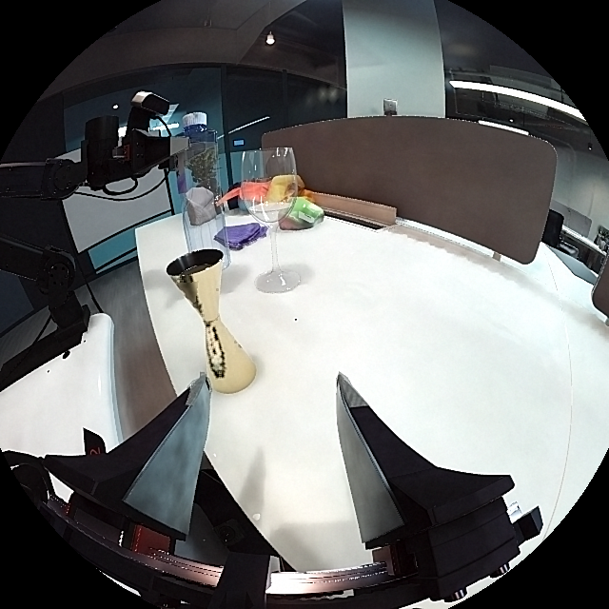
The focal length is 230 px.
Measured from the camera, the clear stemmed glass at column 268, row 197 is twenty-six centimetres away.
Measured from the camera, the farther of the clear water bottle at column 200, row 201 and the gold jigger at column 206, row 265 is the clear water bottle.
Along the camera's viewing axis, the long brown box at column 331, row 204 is seventy-nine centimetres out.
When pixel column 439, row 362 and pixel column 390, row 245 are compared by distance to the camera, the closer is pixel column 439, row 362.
